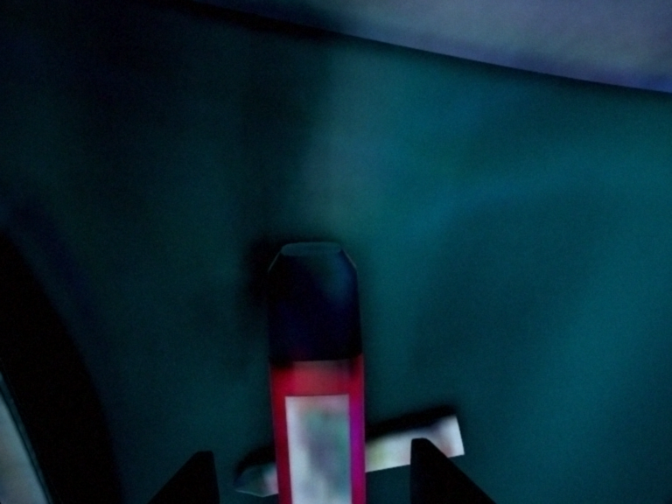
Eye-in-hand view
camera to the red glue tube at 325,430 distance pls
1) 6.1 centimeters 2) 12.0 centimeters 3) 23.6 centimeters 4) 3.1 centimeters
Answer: 2
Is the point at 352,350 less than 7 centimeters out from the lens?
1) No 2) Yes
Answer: 1
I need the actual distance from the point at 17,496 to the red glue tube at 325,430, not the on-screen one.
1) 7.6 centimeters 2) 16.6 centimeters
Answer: 1
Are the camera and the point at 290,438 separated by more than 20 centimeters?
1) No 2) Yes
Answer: 1
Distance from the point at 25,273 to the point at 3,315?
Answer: 0.9 centimeters.
